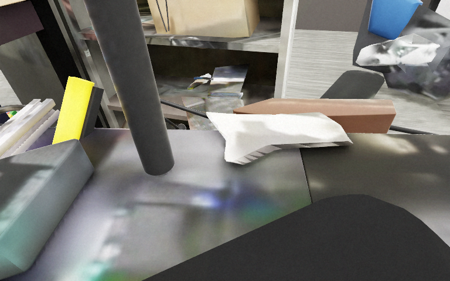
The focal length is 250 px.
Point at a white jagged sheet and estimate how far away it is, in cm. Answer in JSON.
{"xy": [282, 132], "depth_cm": 24.7}
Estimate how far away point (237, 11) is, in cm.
92.7
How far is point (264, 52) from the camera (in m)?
1.36
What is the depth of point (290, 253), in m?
0.16
